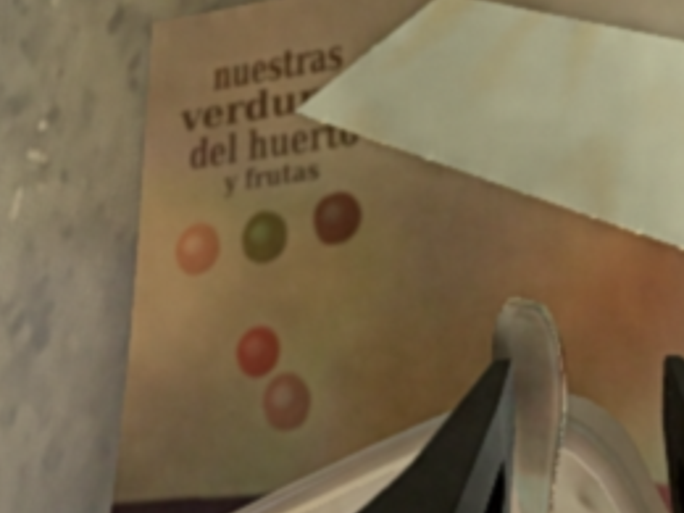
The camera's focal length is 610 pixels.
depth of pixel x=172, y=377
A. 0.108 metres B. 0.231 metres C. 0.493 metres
B
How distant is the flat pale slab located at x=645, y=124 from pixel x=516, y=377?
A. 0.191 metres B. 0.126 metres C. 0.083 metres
C
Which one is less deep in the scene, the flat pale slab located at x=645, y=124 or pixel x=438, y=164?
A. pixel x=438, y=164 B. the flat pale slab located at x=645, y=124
B
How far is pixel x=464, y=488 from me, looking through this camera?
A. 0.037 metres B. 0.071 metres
B
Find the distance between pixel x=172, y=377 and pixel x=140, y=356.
0.014 metres
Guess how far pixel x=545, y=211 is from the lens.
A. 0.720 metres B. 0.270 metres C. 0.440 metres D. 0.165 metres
D
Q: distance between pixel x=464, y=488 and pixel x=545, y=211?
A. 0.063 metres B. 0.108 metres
B
